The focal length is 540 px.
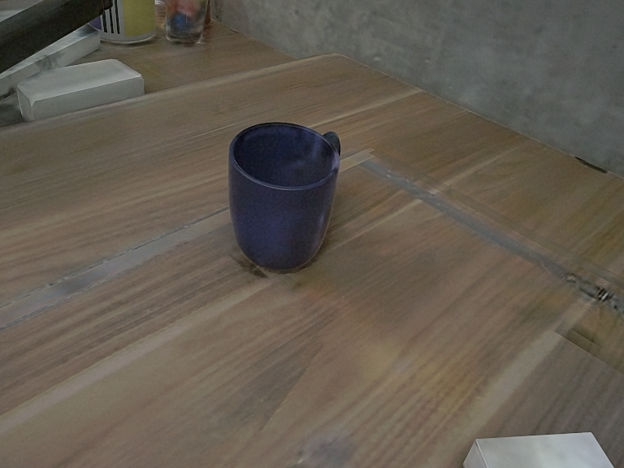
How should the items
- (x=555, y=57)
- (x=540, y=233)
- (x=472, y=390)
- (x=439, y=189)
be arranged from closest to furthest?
(x=472, y=390) → (x=540, y=233) → (x=439, y=189) → (x=555, y=57)

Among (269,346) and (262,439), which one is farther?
(269,346)

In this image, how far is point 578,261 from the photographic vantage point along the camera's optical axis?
47.4 centimetres

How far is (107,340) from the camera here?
13.76 inches

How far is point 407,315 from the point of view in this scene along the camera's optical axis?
397mm

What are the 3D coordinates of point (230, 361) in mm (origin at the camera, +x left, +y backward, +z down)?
(53, -347, 82)

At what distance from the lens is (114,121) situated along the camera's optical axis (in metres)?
0.585

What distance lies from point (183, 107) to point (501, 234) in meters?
0.384

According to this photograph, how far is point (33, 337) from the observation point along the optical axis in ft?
1.130

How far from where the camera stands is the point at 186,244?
1.425 feet

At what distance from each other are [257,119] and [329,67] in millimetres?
212

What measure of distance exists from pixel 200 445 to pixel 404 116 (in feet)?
1.632

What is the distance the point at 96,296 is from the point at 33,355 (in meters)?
0.059

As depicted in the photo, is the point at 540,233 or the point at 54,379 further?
the point at 540,233

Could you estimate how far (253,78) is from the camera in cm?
72.4

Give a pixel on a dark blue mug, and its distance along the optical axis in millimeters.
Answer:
[272, 233], 387 millimeters

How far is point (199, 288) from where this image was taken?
0.396 meters

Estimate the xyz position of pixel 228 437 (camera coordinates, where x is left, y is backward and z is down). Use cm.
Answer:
(4.7, -30.4, 11.6)
